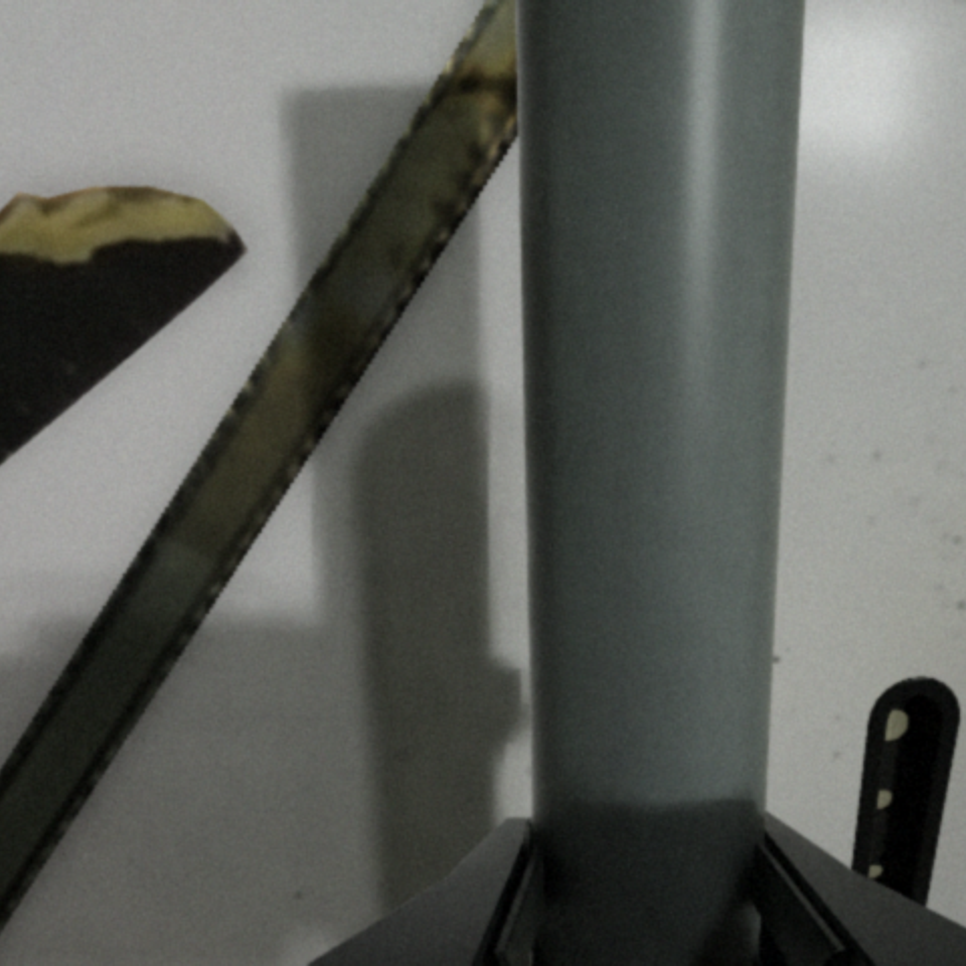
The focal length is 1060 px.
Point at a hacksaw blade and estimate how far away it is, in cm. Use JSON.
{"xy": [9, 828], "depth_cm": 23.2}
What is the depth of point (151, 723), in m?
0.232
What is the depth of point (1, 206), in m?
0.200
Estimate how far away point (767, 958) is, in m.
0.150
